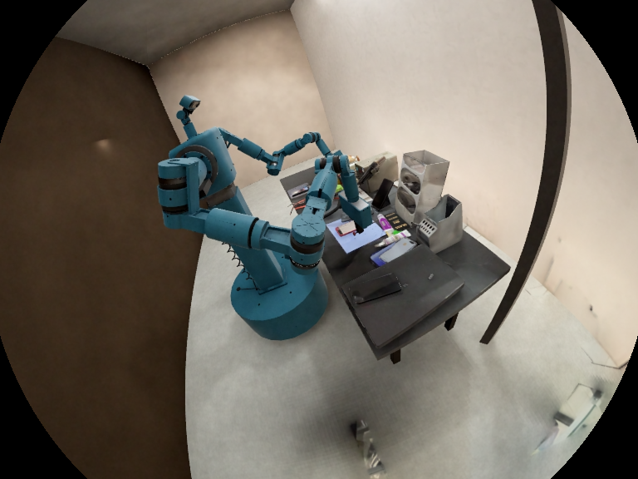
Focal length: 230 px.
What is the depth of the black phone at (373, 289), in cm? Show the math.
True size ≈ 14.9 cm
Endpoints: (353, 296), (398, 281)
Apparent size = sqrt((398 - 353)^2 + (296 - 281)^2) = 47 px
Distance = focal length * true size / apparent size = 230 * 14.9 / 47 = 72.9 cm
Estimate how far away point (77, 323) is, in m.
0.576
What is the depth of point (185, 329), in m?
1.488
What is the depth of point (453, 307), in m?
0.599
